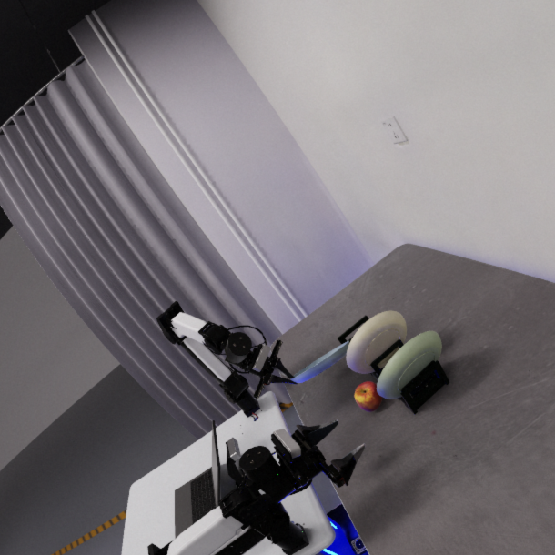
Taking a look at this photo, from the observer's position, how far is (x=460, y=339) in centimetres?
87.1

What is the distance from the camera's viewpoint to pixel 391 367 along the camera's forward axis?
71.8 centimetres

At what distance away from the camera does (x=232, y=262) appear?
2165mm

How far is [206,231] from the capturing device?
2101 millimetres

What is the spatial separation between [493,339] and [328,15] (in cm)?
103.2

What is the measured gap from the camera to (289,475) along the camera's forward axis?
2.033 ft

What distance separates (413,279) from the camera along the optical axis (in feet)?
4.209

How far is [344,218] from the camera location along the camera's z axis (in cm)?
222.9

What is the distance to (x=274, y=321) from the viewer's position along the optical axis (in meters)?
2.285

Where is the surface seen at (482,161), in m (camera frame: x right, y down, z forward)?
(0.503, -0.295, 0.791)

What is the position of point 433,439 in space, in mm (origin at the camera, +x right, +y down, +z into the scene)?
(320, 344, 677)

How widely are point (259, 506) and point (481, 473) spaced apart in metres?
0.412

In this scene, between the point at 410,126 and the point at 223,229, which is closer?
the point at 410,126

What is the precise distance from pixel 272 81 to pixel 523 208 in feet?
4.703

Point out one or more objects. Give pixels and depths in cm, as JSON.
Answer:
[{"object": "cream plate", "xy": [394, 328], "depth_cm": 89.8}, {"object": "black plate rack", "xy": [438, 378], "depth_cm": 77.2}, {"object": "green plate", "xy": [399, 368], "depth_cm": 71.6}]

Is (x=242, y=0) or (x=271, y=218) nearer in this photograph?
(x=242, y=0)

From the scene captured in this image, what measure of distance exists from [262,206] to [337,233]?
487 mm
